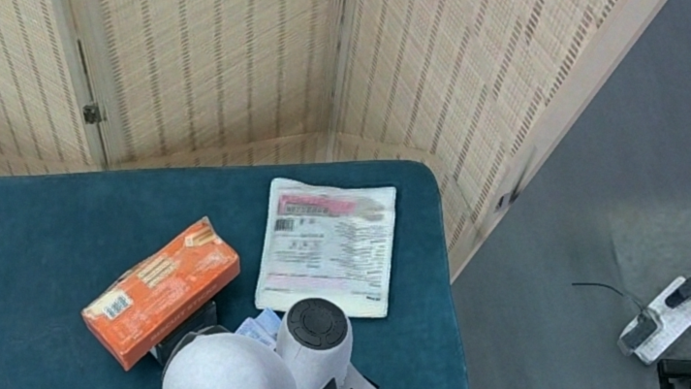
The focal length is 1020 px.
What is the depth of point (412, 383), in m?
1.492
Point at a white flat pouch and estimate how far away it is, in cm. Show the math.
Location: (349, 267)
Endpoints: (264, 243), (391, 253)
Apparent size = √((391 - 264)² + (253 - 243)²) = 127 px
Physical size ≈ 19.6 cm
Depth = focal length · physical size / apparent size = 1020 · 19.6 / 127 = 157.4 cm
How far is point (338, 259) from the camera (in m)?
1.569
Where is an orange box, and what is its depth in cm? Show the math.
Location: (122, 312)
Endpoints: (101, 342), (220, 239)
Apparent size = √((220 - 101)² + (342 - 239)²) = 157 px
Physical size ≈ 22.4 cm
Depth = focal length · physical size / apparent size = 1020 · 22.4 / 157 = 145.5 cm
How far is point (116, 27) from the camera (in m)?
1.505
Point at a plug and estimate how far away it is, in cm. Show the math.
Location: (643, 335)
Endpoints: (620, 349), (652, 317)
Apparent size = √((652 - 620)² + (349 - 317)²) = 45 px
Physical size ≈ 10.1 cm
Depth = focal length · physical size / apparent size = 1020 · 10.1 / 45 = 228.9 cm
